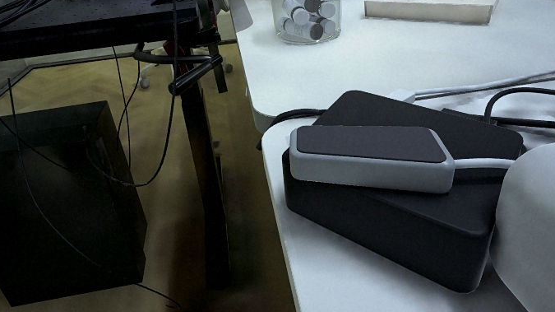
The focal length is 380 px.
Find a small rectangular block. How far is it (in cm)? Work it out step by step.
Pixel: (319, 160)
Opposite edges: (289, 146), (454, 162)
Span in the image = √((454 - 289)² + (162 - 146)²) = 166 px
Physical span ≈ 8.2 cm
Distance = focal length · physical span / span in the image = 380 · 8.2 / 166 = 18.8 cm
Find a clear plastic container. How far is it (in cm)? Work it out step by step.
Pixel: (299, 19)
Opposite edges: (273, 17), (341, 12)
Span in the image = √((341 - 273)² + (17 - 12)²) = 68 px
Physical span ≈ 9.8 cm
Distance = focal length · physical span / span in the image = 380 · 9.8 / 68 = 54.8 cm
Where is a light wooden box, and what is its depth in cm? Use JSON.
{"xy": [477, 6], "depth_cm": 54.1}
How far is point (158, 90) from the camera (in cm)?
228.9
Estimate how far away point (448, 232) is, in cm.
17.5
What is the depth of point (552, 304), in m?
0.147
